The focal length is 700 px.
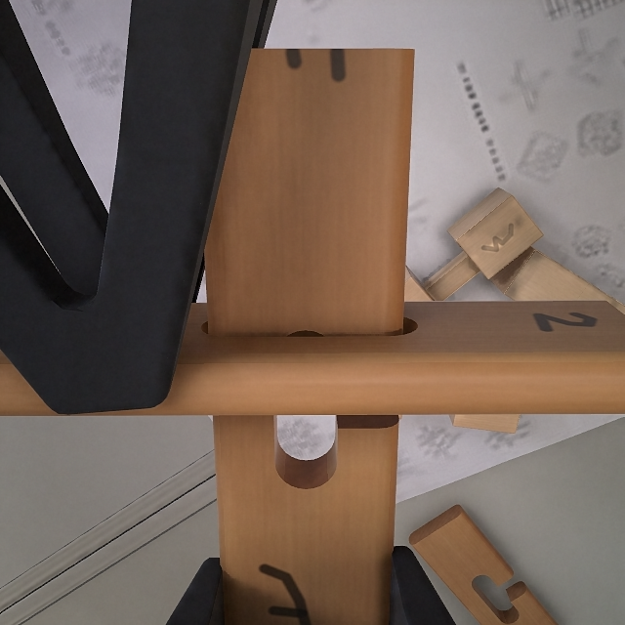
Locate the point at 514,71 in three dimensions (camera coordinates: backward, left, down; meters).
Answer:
(-0.248, -0.072, -0.086)

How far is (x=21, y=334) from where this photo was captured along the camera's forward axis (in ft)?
0.26

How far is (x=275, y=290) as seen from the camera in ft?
0.31

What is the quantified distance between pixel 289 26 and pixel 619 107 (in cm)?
12.2

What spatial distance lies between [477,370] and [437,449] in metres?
0.22

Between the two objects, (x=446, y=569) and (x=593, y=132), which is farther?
(x=446, y=569)

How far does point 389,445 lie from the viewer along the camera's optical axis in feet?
0.34

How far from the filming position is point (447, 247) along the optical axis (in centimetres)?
26.9

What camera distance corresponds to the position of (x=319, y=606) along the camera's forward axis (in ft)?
0.36

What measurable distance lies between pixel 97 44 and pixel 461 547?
24.9 centimetres

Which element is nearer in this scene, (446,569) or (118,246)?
(118,246)

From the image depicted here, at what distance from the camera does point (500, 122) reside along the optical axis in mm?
254

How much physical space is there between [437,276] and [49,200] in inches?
7.09

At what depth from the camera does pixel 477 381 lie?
0.284 feet

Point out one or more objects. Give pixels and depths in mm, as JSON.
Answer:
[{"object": "slotted wood stick", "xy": [463, 544], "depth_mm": 303}, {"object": "square key bar", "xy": [486, 231], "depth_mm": 247}]

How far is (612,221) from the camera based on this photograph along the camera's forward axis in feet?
0.87

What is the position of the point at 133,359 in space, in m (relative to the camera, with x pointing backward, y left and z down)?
(-0.082, 0.021, 0.006)

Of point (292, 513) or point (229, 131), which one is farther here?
point (292, 513)
